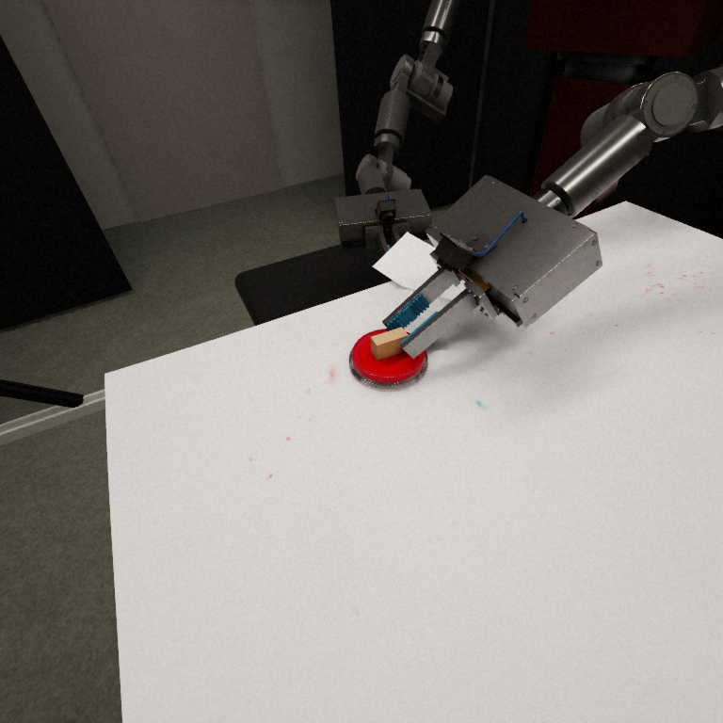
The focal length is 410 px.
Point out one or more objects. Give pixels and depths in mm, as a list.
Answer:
- wooden block stamp (392, 341): 402 mm

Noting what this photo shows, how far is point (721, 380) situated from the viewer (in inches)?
15.43

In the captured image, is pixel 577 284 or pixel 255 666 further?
pixel 577 284

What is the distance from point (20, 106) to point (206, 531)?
69.14 inches

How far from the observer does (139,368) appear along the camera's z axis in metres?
0.446

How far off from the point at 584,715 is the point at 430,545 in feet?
0.388

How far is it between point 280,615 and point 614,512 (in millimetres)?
250

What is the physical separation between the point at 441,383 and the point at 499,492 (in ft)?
0.400

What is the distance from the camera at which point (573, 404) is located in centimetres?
38.1

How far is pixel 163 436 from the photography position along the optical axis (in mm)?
378

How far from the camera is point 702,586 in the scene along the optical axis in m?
0.268

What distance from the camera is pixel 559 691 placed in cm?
23.3

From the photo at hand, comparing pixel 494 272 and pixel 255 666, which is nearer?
pixel 255 666

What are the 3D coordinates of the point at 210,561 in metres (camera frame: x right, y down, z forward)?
(-0.108, 0.143, 0.294)

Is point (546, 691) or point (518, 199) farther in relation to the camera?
point (518, 199)

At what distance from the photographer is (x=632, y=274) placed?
1.732ft

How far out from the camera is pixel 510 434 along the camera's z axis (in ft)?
1.183

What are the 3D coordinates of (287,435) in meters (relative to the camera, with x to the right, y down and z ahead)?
(-0.067, 0.067, 0.373)
